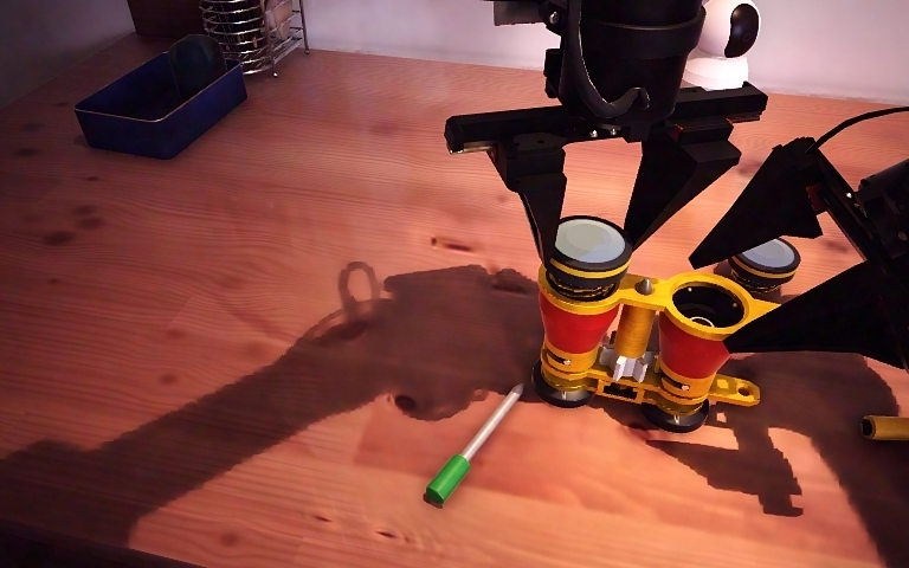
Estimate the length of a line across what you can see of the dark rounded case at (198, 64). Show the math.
True size ≈ 6.0 cm
Opposite edges: (173, 72), (224, 57)
Size in the image = √((224 − 173)² + (72 − 57)²) = 53 px
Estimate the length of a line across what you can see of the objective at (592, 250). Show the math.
True size ≈ 5.2 cm
Opposite edges: (578, 299), (601, 219)
Size in the image = √((601 − 578)² + (299 − 219)²) = 83 px
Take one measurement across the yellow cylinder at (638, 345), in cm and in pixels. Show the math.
True size ≈ 3.0 cm
Opposite edges: (609, 340), (655, 349)
Size in the image = √((655 − 609)² + (349 − 340)²) = 47 px
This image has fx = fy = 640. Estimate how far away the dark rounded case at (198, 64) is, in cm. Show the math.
Distance from the camera = focal length × true size / size in the image = 640 × 6.0 / 53 = 72.5 cm
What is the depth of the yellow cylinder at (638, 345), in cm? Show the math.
Distance from the camera = focal length × true size / size in the image = 640 × 3.0 / 47 = 40.9 cm
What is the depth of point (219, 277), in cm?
53.9
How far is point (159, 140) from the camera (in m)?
0.67
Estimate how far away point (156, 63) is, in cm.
78.3
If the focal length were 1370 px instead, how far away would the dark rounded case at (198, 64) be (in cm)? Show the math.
Distance from the camera = focal length × true size / size in the image = 1370 × 6.0 / 53 = 155.1 cm
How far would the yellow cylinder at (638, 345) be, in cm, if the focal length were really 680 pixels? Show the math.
Distance from the camera = focal length × true size / size in the image = 680 × 3.0 / 47 = 43.4 cm
